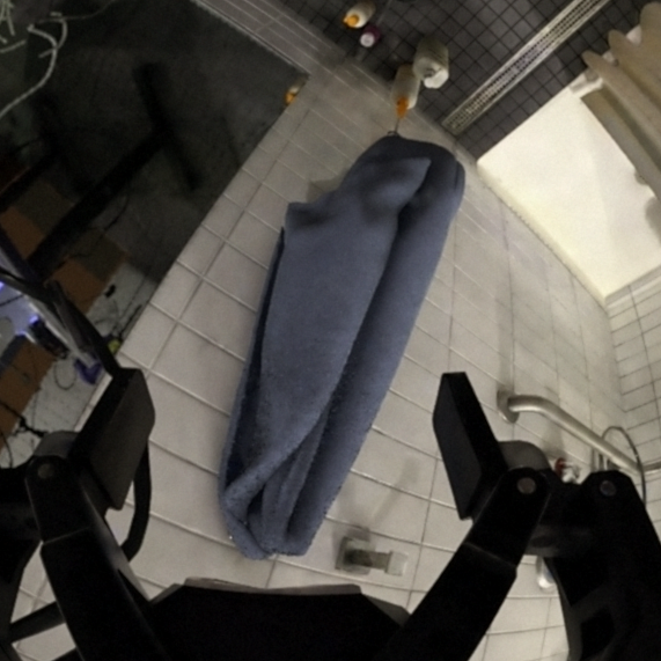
What's the range from the camera to pixel (x=83, y=419) (mm)?

382 mm

What's the range from the camera to the towel at (x=383, y=248) (mm)?

519 mm

What's the range from the camera to pixel (x=151, y=76) (mm)?

567 mm

What's the range from the camera to pixel (x=110, y=183) (mm)?

473 mm

What's the range from the camera to pixel (x=255, y=394) (mm)?

499 mm

What's the range from the camera to pixel (x=655, y=31) (mm)?

599 mm

